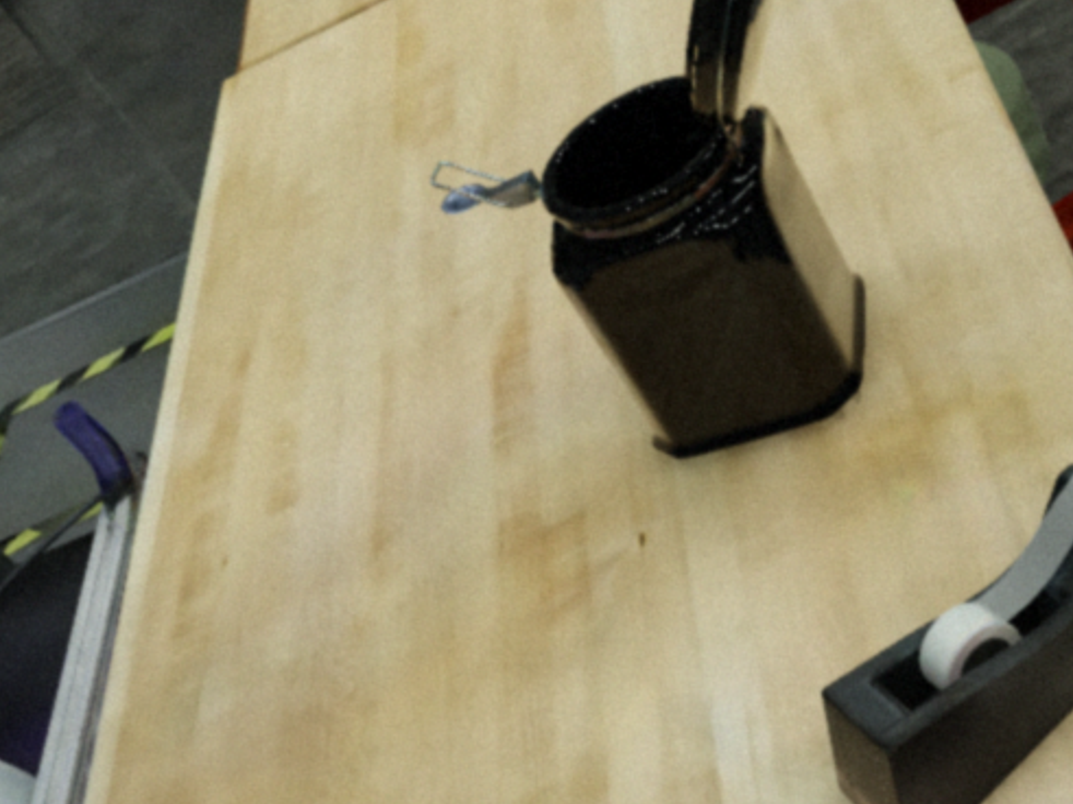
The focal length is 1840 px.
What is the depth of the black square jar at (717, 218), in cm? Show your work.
Physical span ≈ 19.3 cm
Opposite edges: (620, 94), (854, 393)
Span in the image = √((854 − 620)² + (393 − 94)²) = 380 px
Distance from the camera = focal length × physical span / span in the image = 1840 × 19.3 / 380 = 93.5 cm
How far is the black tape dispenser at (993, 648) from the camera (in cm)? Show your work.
Physical span ≈ 6.7 cm
Opposite edges: (951, 607), (1064, 719)
Span in the image = √((1064 − 951)² + (719 − 607)²) = 159 px
Distance from the camera = focal length × physical span / span in the image = 1840 × 6.7 / 159 = 77.5 cm
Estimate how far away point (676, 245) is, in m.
0.87
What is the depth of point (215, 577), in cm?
107.7
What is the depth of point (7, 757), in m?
1.09
